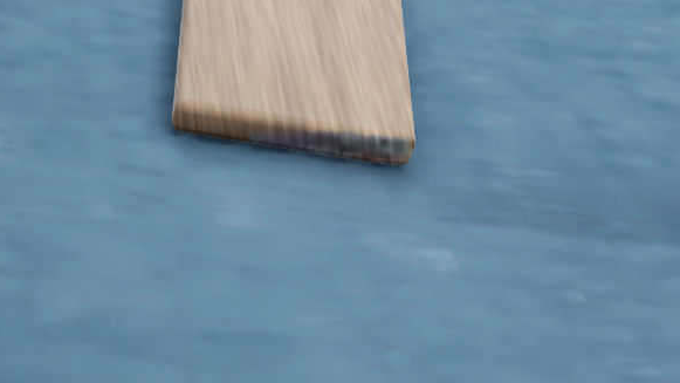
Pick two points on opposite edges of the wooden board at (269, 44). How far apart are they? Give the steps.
Real size ≈ 7.3 cm
Edge pixels: (180, 30), (407, 67)
Size in the image = √((407 - 180)² + (67 - 30)²) = 230 px
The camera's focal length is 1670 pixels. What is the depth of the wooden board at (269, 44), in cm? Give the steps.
Distance = focal length × real size / size in the image = 1670 × 7.3 / 230 = 53.0 cm
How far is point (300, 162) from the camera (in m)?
0.49
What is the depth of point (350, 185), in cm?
48.6
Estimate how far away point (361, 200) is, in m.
0.48
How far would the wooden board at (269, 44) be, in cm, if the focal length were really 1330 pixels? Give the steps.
Distance = focal length × real size / size in the image = 1330 × 7.3 / 230 = 42.2 cm
